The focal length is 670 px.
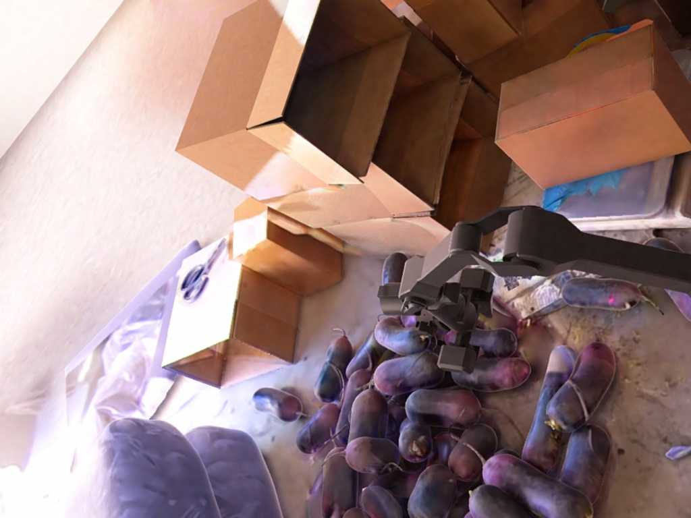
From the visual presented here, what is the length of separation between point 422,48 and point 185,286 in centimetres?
92.7

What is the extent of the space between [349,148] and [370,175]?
6.4cm

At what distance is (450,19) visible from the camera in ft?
4.081

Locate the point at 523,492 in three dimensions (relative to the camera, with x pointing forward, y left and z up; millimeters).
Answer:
(1031, -272, -357)

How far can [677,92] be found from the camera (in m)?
1.060

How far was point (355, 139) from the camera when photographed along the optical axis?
1.208m

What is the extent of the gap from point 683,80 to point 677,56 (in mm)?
102

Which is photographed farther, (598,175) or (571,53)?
(571,53)

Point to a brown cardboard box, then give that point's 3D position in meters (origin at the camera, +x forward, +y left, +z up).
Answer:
[640,90], at (0.989, -0.432, 0.248)

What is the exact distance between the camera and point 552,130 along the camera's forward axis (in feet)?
3.599

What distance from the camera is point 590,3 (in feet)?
4.263

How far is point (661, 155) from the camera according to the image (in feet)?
3.627

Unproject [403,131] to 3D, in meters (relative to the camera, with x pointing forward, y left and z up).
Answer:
(1.445, -0.124, 0.273)

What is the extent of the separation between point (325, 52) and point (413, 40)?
0.572 ft

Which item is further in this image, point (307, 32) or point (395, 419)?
point (395, 419)

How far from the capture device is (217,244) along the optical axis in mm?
1834

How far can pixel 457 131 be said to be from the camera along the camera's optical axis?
158.0cm

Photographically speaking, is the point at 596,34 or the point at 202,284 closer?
the point at 596,34
